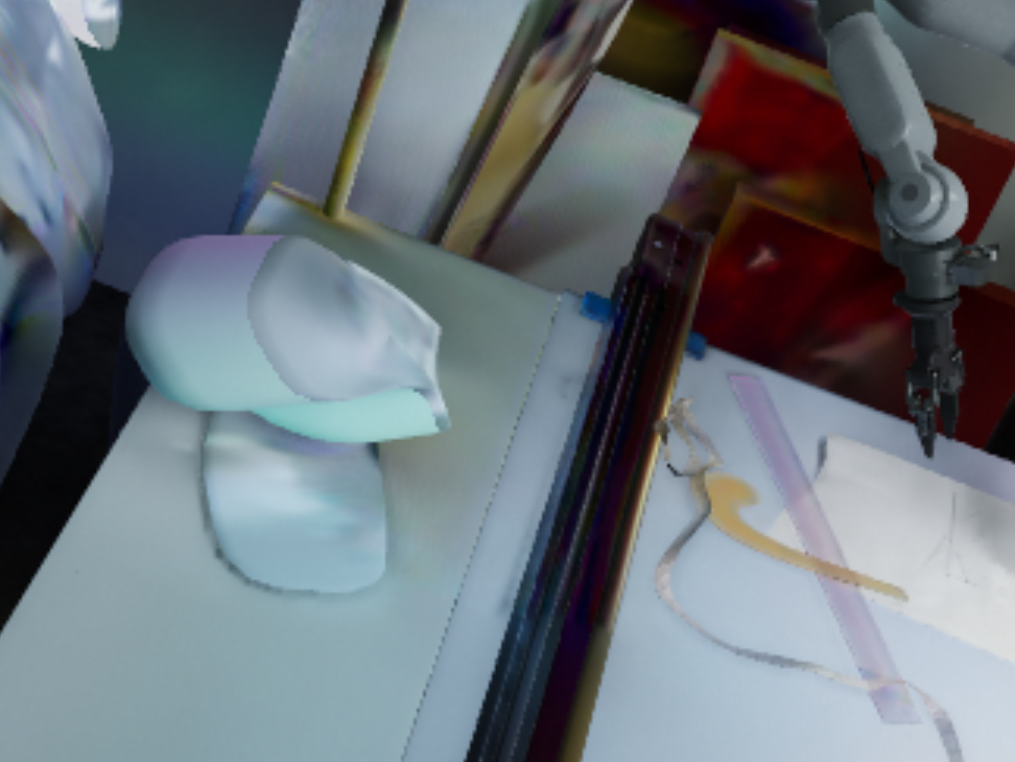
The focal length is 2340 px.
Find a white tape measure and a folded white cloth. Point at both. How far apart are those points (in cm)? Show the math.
White tape measure: at (678, 544), depth ≈ 274.6 cm
Folded white cloth: at (264, 333), depth ≈ 250.3 cm
Offset in the image plane ≈ 51.3 cm
Depth offset = 274.6 - 250.3 = 24.3 cm
Distance = √(offset in the image plane² + depth offset²) = √(51.3² + 24.3²) = 56.8 cm
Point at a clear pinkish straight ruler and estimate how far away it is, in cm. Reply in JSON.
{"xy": [803, 518], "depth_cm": 287.9}
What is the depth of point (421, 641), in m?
2.472
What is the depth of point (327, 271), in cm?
262.1
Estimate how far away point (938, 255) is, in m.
2.752
